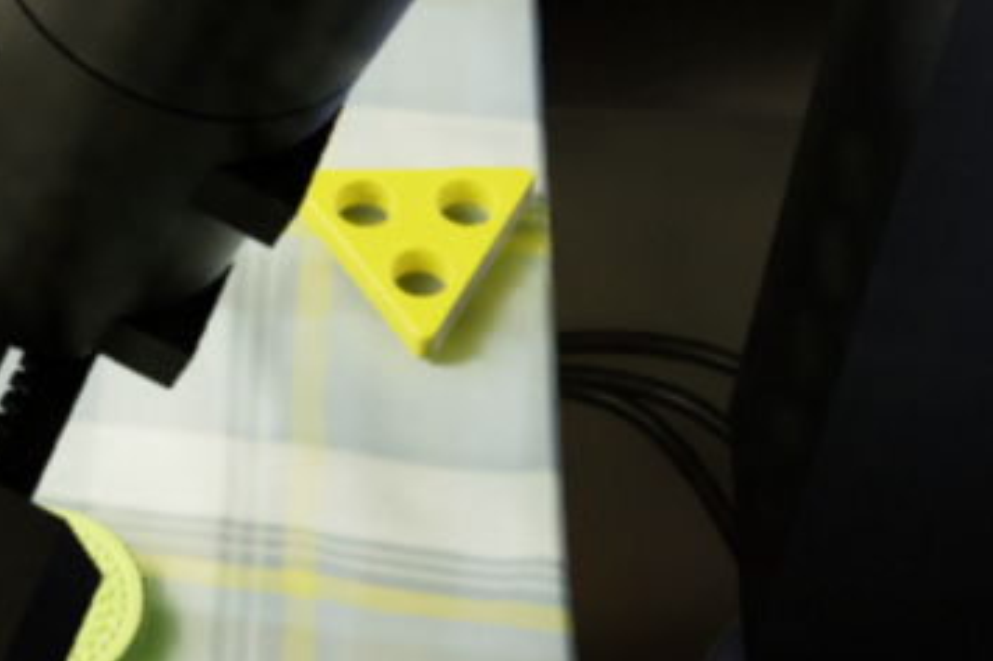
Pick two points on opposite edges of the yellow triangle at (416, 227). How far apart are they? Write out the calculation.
Physical size ≈ 4.2 cm
Endpoints: (324, 170), (484, 270)
Size in the image = √((484 − 324)² + (270 − 170)²) = 189 px
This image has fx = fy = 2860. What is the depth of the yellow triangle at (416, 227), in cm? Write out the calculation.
Distance = focal length × physical size ÷ size in the image = 2860 × 4.2 ÷ 189 = 63.6 cm
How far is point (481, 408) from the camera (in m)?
0.589
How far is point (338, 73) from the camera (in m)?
0.361
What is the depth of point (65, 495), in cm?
57.7
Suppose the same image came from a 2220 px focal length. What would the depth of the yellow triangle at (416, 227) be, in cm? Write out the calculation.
Distance = focal length × physical size ÷ size in the image = 2220 × 4.2 ÷ 189 = 49.3 cm
